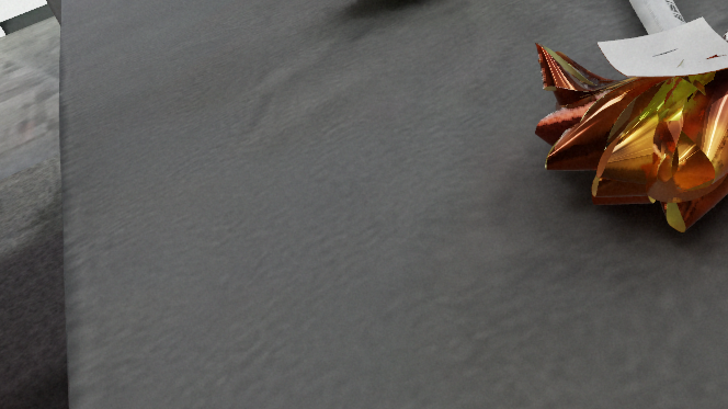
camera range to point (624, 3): 245 mm.
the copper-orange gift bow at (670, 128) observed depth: 135 mm.
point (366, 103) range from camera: 242 mm.
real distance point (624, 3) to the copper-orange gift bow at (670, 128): 130 mm.
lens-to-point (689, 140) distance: 134 mm.
